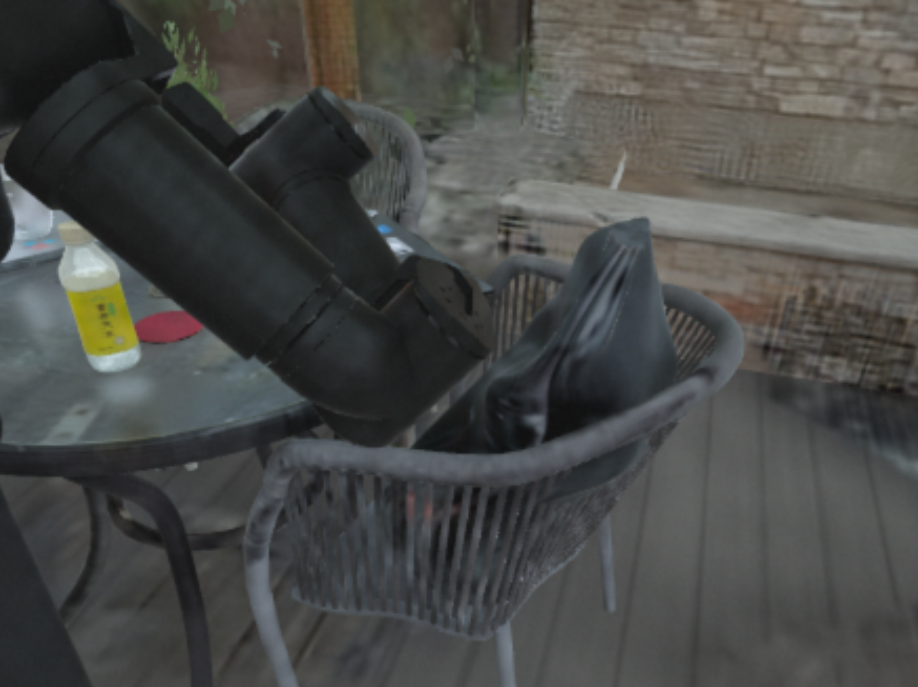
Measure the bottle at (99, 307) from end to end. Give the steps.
Real size ≈ 15.0 cm
Opposite edges: (79, 246), (121, 371)
Size in the image = √((121 − 79)² + (371 − 246)²) = 132 px
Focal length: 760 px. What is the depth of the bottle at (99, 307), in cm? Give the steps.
Depth = focal length × real size / size in the image = 760 × 15.0 / 132 = 86.4 cm
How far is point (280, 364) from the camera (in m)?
0.484
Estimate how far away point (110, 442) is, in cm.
77.9
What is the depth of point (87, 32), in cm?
44.9
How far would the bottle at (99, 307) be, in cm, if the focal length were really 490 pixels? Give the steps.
Depth = focal length × real size / size in the image = 490 × 15.0 / 132 = 55.7 cm
